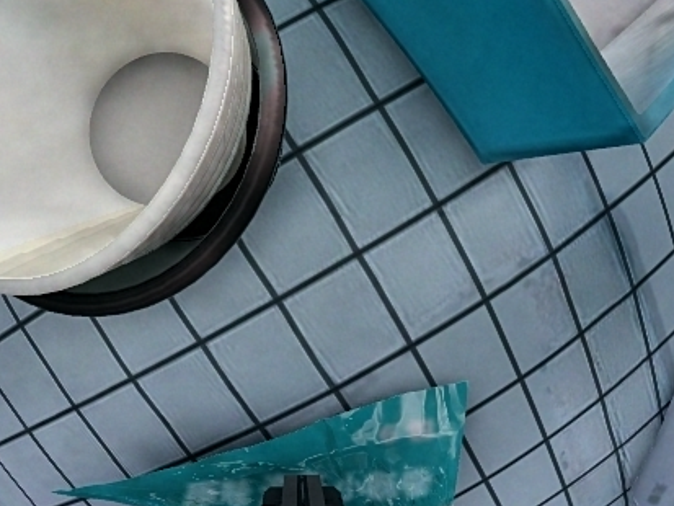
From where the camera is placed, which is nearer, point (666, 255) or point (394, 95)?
point (394, 95)

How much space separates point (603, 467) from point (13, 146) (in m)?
0.317

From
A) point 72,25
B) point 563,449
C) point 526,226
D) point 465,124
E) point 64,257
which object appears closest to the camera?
point 64,257

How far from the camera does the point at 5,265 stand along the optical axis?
59mm

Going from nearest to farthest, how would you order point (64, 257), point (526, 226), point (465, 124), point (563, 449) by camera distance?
1. point (64, 257)
2. point (465, 124)
3. point (526, 226)
4. point (563, 449)

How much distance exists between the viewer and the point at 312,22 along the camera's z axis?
162 millimetres

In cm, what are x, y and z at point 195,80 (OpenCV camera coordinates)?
(-4.5, -5.5, 13.1)

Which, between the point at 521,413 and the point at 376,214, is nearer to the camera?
the point at 376,214

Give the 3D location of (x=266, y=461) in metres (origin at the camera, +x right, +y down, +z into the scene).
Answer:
(-0.029, 0.092, 0.182)

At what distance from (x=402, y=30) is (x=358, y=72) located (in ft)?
0.085

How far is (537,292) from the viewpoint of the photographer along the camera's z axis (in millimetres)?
191

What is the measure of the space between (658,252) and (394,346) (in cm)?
15.0

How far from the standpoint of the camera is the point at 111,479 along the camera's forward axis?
0.188 metres

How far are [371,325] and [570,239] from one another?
0.099m

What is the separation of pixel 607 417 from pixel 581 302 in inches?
3.14

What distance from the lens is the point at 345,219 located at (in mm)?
178

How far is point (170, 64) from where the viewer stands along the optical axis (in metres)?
0.130

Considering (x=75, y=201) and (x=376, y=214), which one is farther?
(x=376, y=214)

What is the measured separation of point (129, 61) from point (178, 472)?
0.530ft

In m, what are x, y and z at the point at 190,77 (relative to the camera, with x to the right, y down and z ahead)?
(-0.047, -0.056, 0.131)

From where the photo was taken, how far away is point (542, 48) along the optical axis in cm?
8.7

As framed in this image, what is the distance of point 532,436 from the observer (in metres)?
0.207

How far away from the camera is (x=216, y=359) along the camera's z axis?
18.3cm
